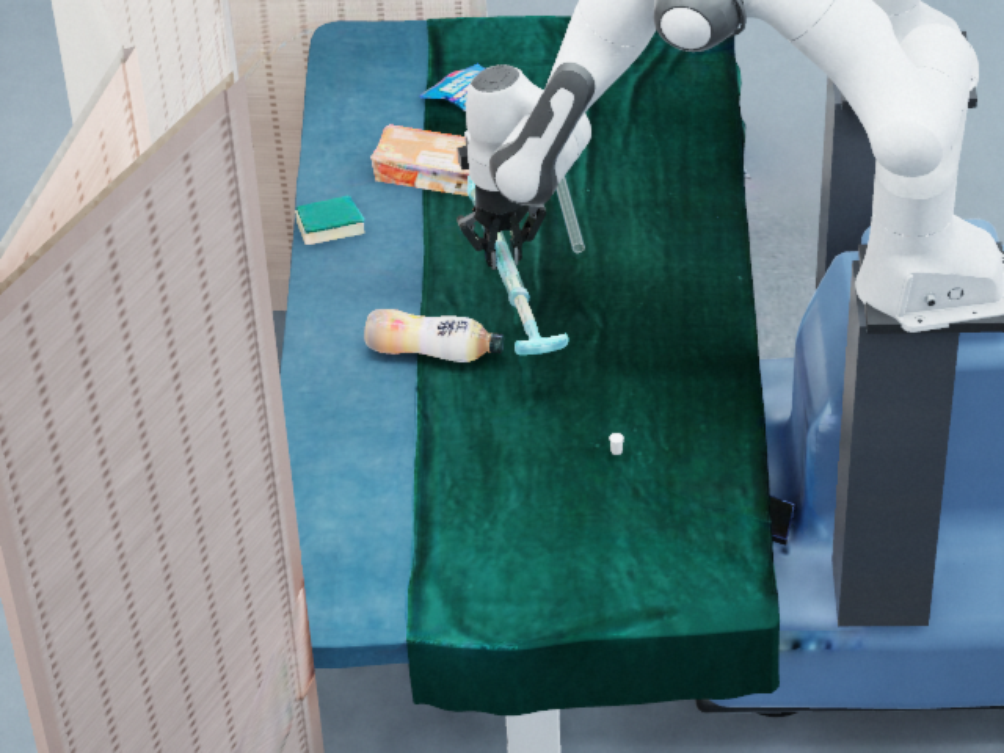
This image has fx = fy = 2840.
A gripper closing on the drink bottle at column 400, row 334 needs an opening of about 0.06 m.
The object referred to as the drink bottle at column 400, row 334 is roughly 0.18 m long.
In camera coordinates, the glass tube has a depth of 4.40 m.
